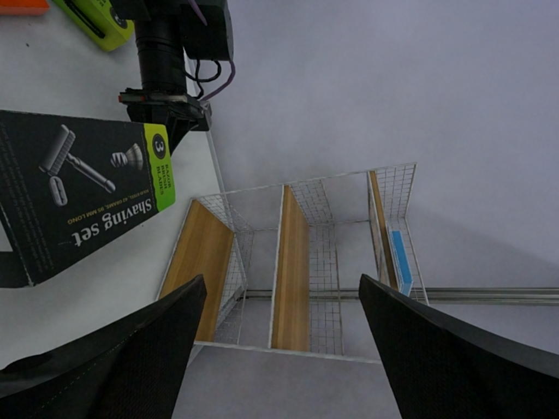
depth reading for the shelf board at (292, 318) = 15.0in
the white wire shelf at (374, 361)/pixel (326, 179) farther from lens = Pixel (326, 179)
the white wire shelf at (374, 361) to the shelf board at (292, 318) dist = 5.9in
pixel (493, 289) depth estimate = 21.3in
